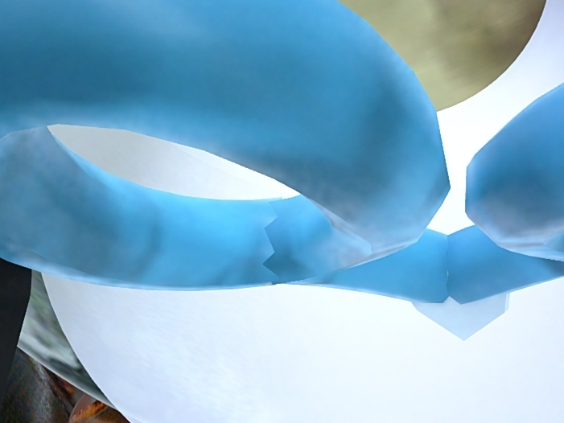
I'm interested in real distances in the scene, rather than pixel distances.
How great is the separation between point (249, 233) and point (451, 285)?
32 millimetres

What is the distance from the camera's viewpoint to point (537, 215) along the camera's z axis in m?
0.064

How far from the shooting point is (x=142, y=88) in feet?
0.133

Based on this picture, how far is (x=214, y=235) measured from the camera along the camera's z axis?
0.098 metres

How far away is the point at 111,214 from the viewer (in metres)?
0.080

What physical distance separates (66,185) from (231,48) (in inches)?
1.25

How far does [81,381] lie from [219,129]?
0.873ft

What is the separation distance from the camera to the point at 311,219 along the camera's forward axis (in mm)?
94

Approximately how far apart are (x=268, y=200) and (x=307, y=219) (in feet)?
0.034

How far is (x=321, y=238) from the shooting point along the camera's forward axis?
0.298 ft

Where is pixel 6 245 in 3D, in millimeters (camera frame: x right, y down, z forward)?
(-18, 2, 70)

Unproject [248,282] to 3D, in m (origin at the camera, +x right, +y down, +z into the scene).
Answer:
(-0.003, 0.007, 0.103)

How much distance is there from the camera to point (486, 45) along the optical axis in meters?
0.352

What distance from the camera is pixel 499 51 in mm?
352

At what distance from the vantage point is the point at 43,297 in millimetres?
299

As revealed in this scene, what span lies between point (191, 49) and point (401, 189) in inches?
0.78

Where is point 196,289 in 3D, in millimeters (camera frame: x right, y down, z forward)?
(-8, 8, 103)
